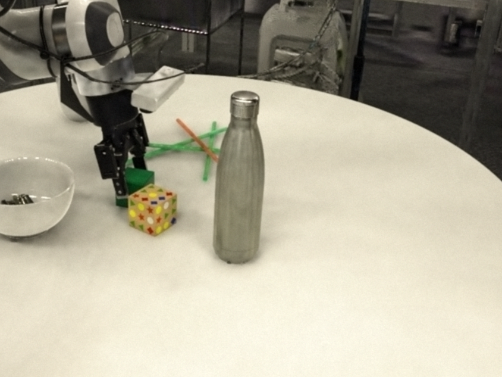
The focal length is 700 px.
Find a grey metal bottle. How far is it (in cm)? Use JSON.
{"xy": [232, 166], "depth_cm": 95.0}
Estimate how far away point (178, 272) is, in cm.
100.0
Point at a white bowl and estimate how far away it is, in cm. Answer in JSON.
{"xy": [24, 219], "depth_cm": 99.4}
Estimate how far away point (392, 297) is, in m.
0.98
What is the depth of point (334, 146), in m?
1.41
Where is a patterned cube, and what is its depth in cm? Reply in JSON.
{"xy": [149, 207], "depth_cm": 105.7}
